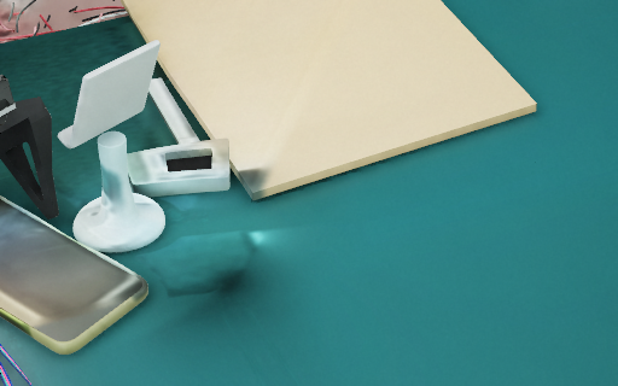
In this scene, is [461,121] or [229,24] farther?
[229,24]

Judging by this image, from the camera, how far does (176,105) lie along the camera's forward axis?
4.320 ft

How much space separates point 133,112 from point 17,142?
89mm

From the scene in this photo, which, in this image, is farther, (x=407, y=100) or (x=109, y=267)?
(x=407, y=100)

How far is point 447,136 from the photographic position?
4.228 ft

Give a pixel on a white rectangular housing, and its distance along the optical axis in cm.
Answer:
(158, 165), 124.3 cm

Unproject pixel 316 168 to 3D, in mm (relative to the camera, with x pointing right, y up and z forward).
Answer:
(6, 19, 1244)

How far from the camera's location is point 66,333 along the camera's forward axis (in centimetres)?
109.2

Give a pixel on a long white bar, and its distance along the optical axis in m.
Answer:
[182,127], 1.291 m

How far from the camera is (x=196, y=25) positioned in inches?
55.68

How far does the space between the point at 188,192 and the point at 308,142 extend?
0.106 metres

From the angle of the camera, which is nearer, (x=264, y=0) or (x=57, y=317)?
(x=57, y=317)

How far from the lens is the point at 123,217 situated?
1.183m

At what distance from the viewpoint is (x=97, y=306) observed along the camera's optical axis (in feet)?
3.654

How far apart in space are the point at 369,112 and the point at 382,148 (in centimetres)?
5.1

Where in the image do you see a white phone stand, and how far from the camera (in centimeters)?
[130,226], 118.6 centimeters

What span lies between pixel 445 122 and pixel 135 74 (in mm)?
286

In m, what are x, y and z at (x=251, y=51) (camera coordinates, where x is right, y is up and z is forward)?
(-0.049, 0.121, 1.380)

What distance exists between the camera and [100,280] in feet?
3.728

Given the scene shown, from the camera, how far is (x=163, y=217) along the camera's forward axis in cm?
120.1
